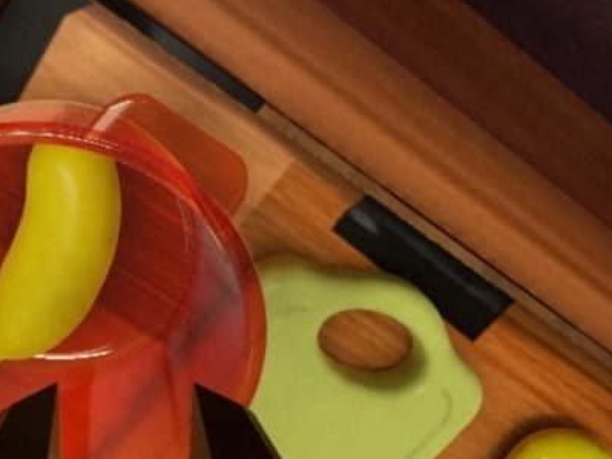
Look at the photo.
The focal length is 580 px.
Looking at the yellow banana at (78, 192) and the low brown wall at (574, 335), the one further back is the low brown wall.
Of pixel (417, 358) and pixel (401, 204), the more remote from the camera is pixel (417, 358).
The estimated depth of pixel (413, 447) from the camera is 0.193 m.
